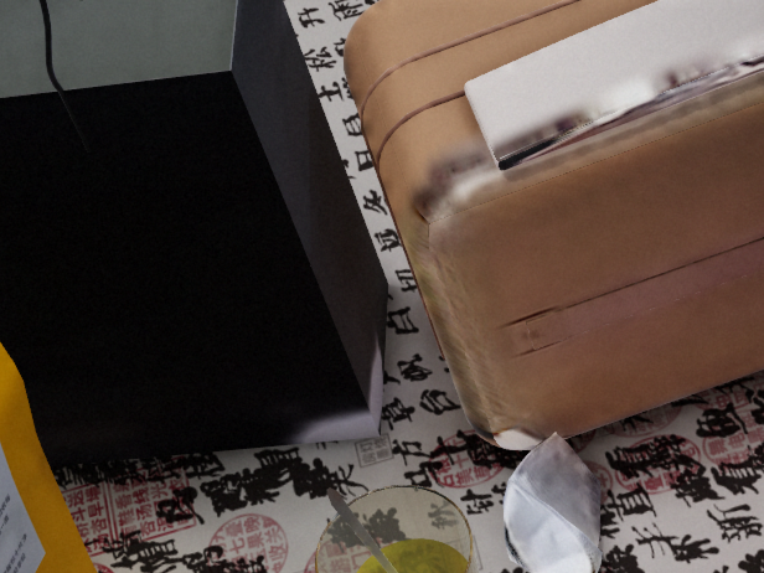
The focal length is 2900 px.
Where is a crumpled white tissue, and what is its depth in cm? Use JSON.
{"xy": [551, 491], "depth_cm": 151.2}
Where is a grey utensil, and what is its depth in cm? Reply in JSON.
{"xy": [340, 509], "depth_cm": 142.5}
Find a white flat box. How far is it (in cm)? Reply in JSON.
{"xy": [593, 68], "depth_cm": 136.3}
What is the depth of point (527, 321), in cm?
143.3
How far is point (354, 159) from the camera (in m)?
1.686
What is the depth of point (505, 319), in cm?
142.9
